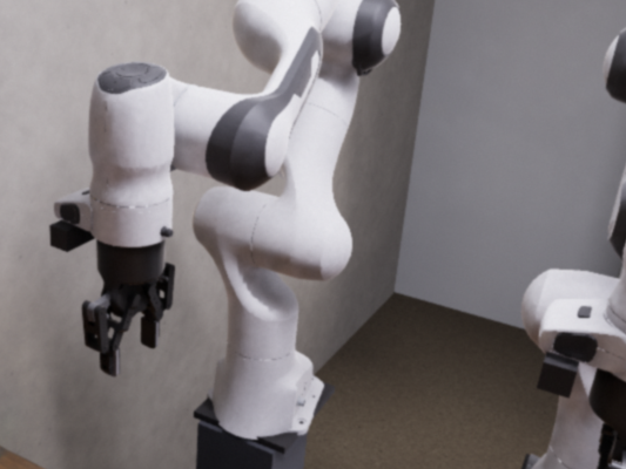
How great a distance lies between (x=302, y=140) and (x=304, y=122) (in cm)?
2.8

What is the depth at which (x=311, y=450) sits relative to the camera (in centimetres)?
254.5

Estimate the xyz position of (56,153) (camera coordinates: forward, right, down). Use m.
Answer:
(1.388, -0.486, -0.155)

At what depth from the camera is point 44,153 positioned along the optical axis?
1.357 m

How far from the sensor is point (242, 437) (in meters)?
1.216

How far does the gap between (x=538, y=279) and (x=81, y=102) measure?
90.1 cm

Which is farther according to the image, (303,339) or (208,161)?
(303,339)

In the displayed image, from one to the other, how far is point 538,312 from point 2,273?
92.2cm

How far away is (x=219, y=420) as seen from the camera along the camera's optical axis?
123.1cm

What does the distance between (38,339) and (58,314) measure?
66 mm

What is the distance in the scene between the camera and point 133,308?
82.3 centimetres

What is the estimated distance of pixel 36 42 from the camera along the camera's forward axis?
1.279 metres

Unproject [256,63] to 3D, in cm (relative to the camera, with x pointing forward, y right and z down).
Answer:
(96.1, -7.4, -21.8)

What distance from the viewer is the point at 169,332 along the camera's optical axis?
6.278 ft

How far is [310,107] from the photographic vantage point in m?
1.131

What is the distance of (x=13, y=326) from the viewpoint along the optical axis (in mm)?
1390

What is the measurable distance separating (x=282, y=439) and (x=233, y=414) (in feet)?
0.288

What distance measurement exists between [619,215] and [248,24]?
0.499m

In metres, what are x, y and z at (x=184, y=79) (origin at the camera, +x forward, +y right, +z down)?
(1.710, -0.296, -0.357)
